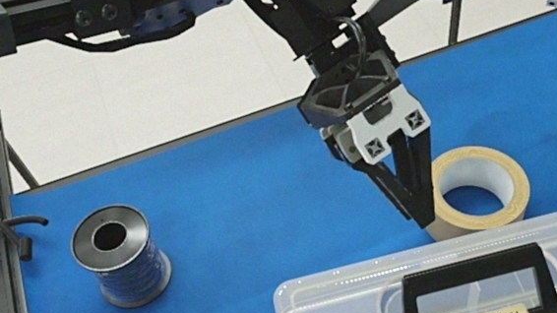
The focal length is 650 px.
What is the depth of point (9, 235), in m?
0.74
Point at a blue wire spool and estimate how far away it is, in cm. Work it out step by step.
Position in the image: (129, 280)
Edge pixels: (95, 210), (146, 305)
Size in the image = √((146 - 95)² + (305 - 210)²) = 108 px
Actual size ≈ 11.5 cm
Depth = focal length · actual size / size in the image = 650 · 11.5 / 108 = 69.2 cm
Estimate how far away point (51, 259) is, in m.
0.75
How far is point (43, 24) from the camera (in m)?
0.36
